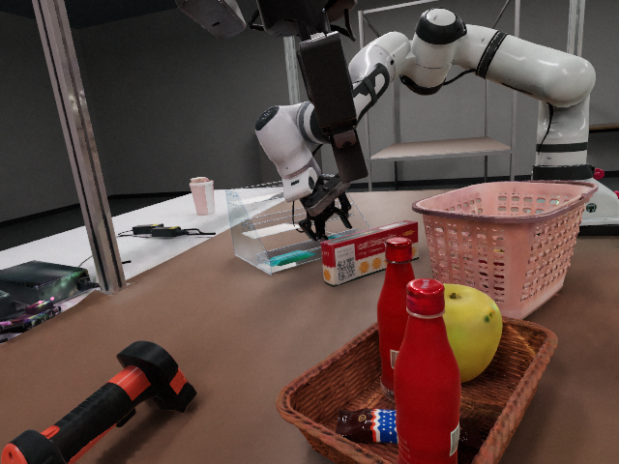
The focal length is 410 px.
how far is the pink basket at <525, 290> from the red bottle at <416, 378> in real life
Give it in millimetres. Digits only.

367

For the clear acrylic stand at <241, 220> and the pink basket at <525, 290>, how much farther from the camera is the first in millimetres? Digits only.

415

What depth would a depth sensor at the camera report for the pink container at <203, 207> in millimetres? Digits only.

1708

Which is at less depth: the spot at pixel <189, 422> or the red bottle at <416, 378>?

red bottle at <416, 378>

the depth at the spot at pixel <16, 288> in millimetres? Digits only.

881

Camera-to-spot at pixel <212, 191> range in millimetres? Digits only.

1721

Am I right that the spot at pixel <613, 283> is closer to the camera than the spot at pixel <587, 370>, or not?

no

